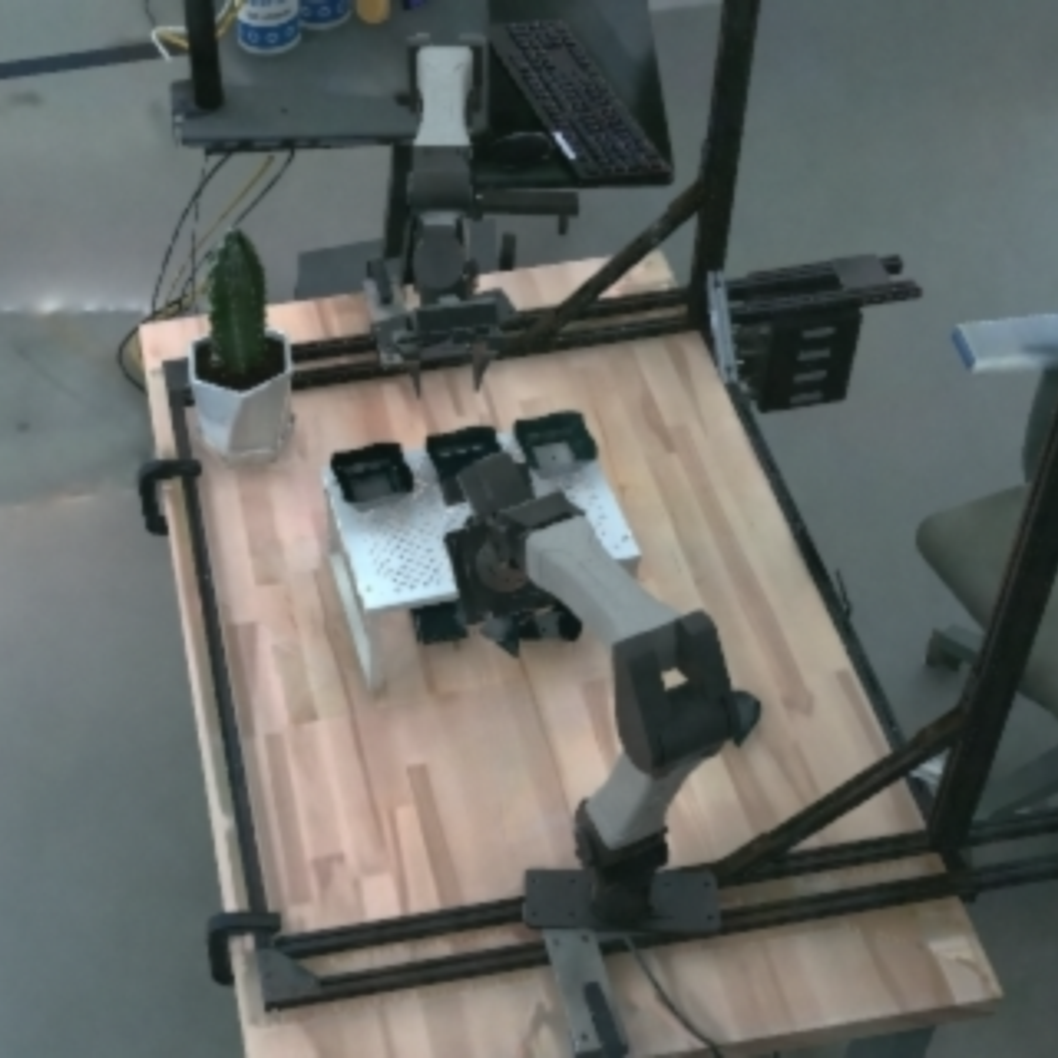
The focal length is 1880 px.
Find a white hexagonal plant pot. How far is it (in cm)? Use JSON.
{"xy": [229, 368], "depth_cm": 238.5}
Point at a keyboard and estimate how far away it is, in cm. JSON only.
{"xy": [540, 77], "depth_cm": 291.4}
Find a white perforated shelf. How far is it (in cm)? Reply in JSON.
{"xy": [348, 524], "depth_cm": 217.1}
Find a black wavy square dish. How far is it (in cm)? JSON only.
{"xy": [358, 457], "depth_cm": 220.9}
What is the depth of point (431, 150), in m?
2.142
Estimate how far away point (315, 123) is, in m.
2.747
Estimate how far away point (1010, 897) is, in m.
2.914
